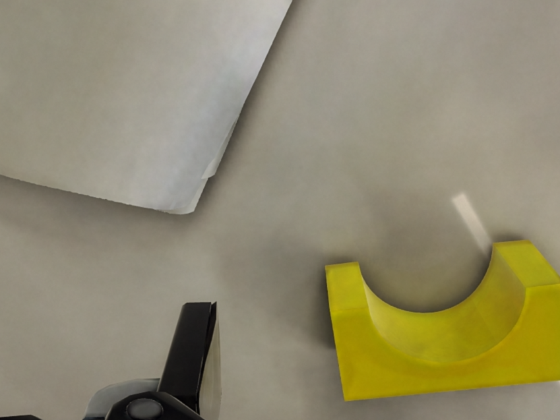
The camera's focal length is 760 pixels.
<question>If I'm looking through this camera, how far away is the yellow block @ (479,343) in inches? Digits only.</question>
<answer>8.3</answer>
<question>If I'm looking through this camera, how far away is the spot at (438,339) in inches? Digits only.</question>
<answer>8.6</answer>
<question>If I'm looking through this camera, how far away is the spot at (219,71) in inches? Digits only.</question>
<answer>7.9</answer>
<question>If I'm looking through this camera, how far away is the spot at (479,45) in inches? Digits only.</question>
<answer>8.4</answer>
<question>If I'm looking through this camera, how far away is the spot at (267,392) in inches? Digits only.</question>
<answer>9.7</answer>
